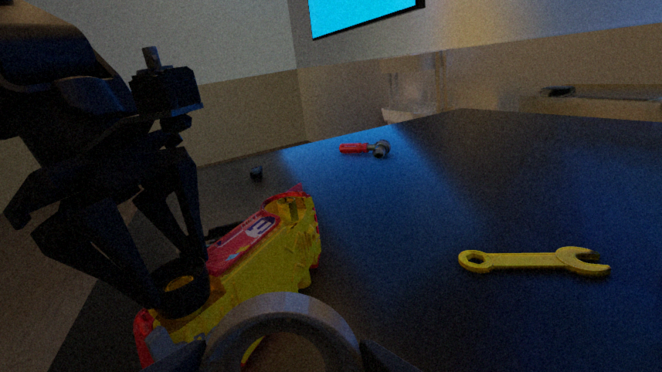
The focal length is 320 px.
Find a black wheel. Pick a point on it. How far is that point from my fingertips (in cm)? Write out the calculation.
Where the fingertips would meet: at (282, 364), depth ≈ 7.7 cm
Black wheel: at (173, 300), depth ≈ 20.7 cm
Ahead = object depth - fingertip depth = 20.7 - 7.7 = 13.0 cm
Right of the fingertips ≈ -7.4 cm
Down from the fingertips ≈ 4.2 cm
Total distance = √(ahead² + right² + down²) = √(13.0² + (-7.4)² + 4.2²) = 15.5 cm
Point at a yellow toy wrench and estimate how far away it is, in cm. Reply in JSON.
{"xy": [553, 259], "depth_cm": 33.7}
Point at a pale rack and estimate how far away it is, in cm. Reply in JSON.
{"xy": [415, 65], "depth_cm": 163.2}
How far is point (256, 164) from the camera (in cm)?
87.6
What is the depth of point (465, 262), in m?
0.35
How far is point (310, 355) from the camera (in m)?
0.28
